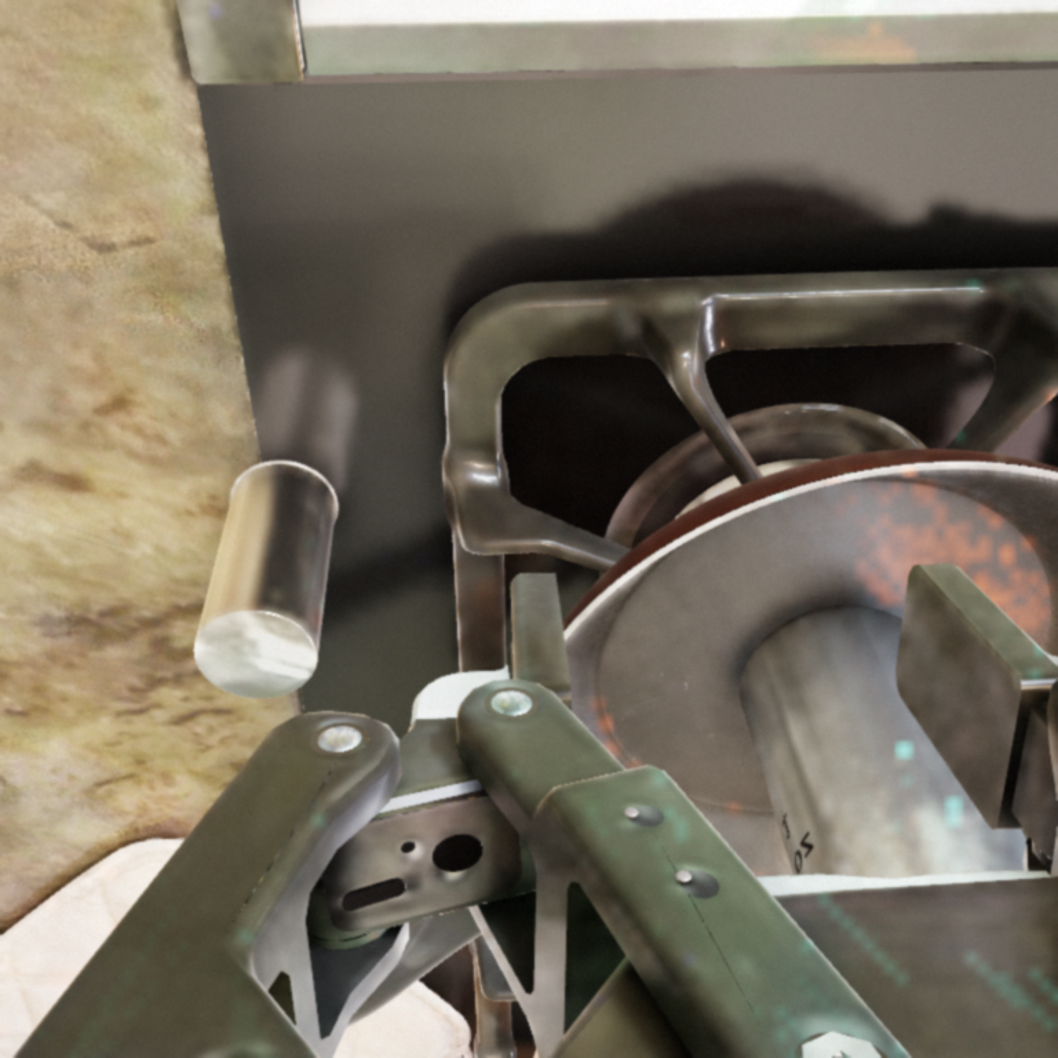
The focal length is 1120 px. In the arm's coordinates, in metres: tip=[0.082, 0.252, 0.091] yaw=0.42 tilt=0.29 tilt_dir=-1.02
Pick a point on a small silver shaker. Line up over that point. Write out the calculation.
Small silver shaker: at (287, 542)
Where the gripper would land: (595, 196)
Gap right in the picture ≈ -0.091 m
Gap up in the picture ≈ -0.084 m
Picture right, in the arm's axes = (cos(yaw), sin(yaw)) = (cos(0.42), sin(0.42)) = (0.913, 0.408)
Picture up, in the arm's axes = (-sin(yaw), cos(yaw)) = (-0.408, 0.913)
Move = gap right * picture right + gap up * picture up = -0.091 * (0.913, 0.408) + (-0.084) * (-0.408, 0.913) = (-0.049, -0.114) m
Target = tip + move = (0.082, 0.252) + (-0.049, -0.114) = (0.033, 0.138) m
Distance to move = sqrt((-0.049)^2 + (-0.114)^2) = 0.124 m
Already lined up (within 0.02 m)? 0.124 >= 0.02, so no
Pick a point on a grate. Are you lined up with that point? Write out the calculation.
Grate: at (1025, 306)
Where the gripper would land: (595, 196)
Gap right in the picture ≈ 0.115 m
Gap up in the picture ≈ -0.021 m
Picture right, in the arm's axes = (cos(yaw), sin(yaw)) = (cos(0.42), sin(0.42)) = (0.913, 0.408)
Picture up, in the arm's axes = (-sin(yaw), cos(yaw)) = (-0.408, 0.913)
Move = gap right * picture right + gap up * picture up = 0.115 * (0.913, 0.408) + (-0.021) * (-0.408, 0.913) = (0.114, 0.028) m
Target = tip + move = (0.082, 0.252) + (0.114, 0.028) = (0.196, 0.280) m
Distance to move = sqrt(0.114^2 + 0.028^2) = 0.117 m
Lined up (within 0.02 m)? 0.117 >= 0.02, so no
